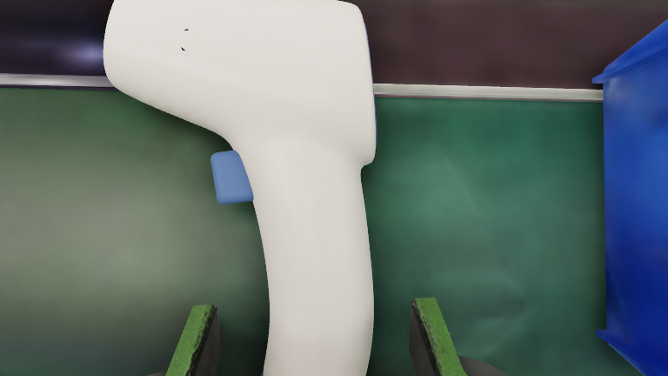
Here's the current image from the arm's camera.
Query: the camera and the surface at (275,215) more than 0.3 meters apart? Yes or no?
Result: No.
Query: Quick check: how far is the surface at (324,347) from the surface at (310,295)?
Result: Approx. 0.02 meters.
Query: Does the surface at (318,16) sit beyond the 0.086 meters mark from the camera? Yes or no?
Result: Yes.
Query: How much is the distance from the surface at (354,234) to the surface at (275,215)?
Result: Approx. 0.03 meters.
